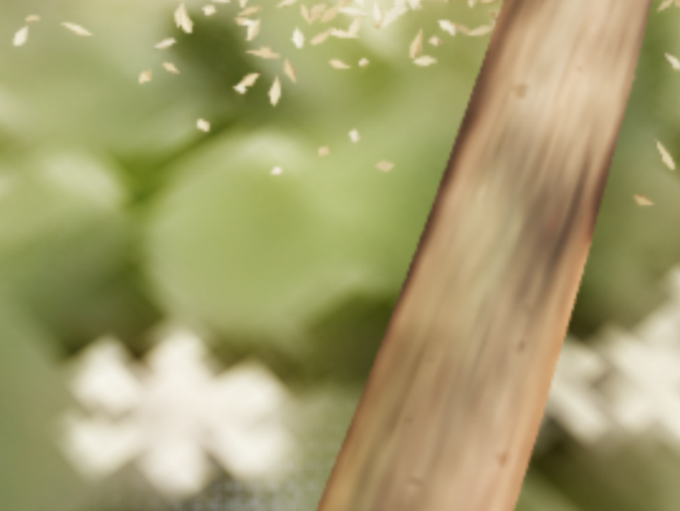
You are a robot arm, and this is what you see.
**From the camera, how far is the point at (491, 201)?**
16.5 centimeters

**Calculate the distance from the point at (552, 79) to the brown stick located at (443, 413).**
5.0 centimeters

**Along the viewing direction, how far away is the brown stick located at (443, 413)?**
14.8 centimeters

